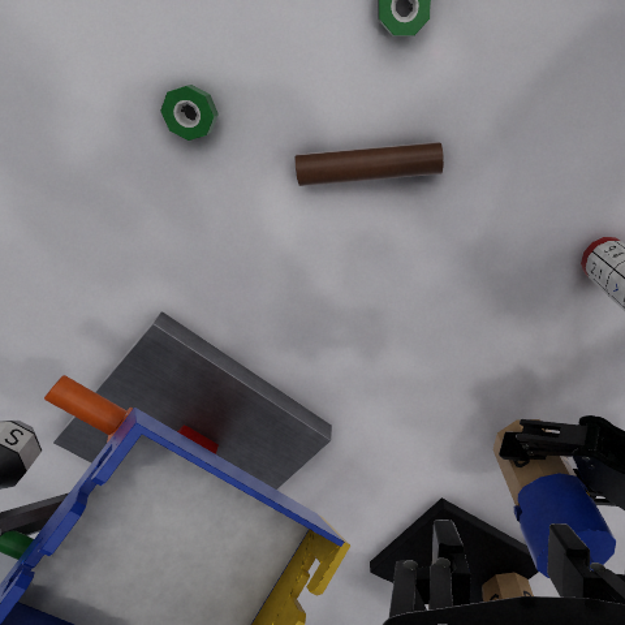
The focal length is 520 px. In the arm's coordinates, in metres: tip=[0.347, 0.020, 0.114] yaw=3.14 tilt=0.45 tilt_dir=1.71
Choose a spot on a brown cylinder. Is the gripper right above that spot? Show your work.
Brown cylinder: pixel (404, 154)
Spot straight below the gripper: (423, 301)
Error right in the picture ~ -0.021 m
Error up in the picture ~ 0.101 m
Picture right, in the arm's axes = (cos(yaw), sin(yaw)) = (cos(3.14), sin(3.14)) = (-1.000, 0.002)
Picture up, in the arm's axes = (-sin(yaw), cos(yaw)) = (-0.002, -1.000)
Move = error right * picture right + error up * picture up = -0.021 * (-1.000, 0.002) + 0.101 * (-0.002, -1.000) = (0.021, -0.101) m
Goal = tip + move = (0.347, 0.020) + (0.021, -0.101) = (0.368, -0.081) m
Length of the move = sqrt(0.021**2 + (-0.101)**2) = 0.103 m
Lined up (within 0.02 m)? 0.103 >= 0.02, so no
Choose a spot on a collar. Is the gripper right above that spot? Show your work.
Collar: pixel (387, 17)
Spot straight below the gripper: (423, 301)
Error right in the picture ~ -0.032 m
Error up in the picture ~ 0.168 m
Picture right, in the arm's axes = (cos(yaw), sin(yaw)) = (cos(3.14), sin(3.14)) = (-1.000, 0.002)
Picture up, in the arm's axes = (-sin(yaw), cos(yaw)) = (-0.002, -1.000)
Move = error right * picture right + error up * picture up = -0.032 * (-1.000, 0.002) + 0.168 * (-0.002, -1.000) = (0.032, -0.168) m
Goal = tip + move = (0.347, 0.020) + (0.032, -0.168) = (0.379, -0.148) m
Length of the move = sqrt(0.032**2 + (-0.168)**2) = 0.171 m
Lined up (within 0.02 m)? 0.171 >= 0.02, so no
